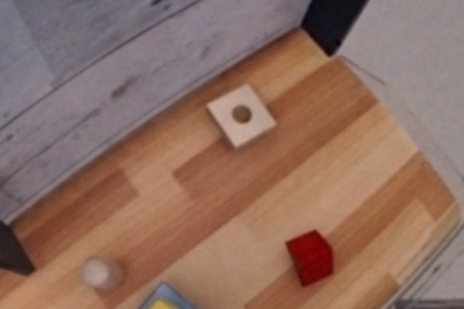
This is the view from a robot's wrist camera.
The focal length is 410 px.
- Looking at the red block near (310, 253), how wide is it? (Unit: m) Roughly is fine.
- It's about 0.03 m across.
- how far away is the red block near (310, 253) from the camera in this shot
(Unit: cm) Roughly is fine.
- 30 cm from the camera.
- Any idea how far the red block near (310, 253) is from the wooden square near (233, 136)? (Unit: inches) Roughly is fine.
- approx 4 in
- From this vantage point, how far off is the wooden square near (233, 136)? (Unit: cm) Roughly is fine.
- It's 32 cm away.
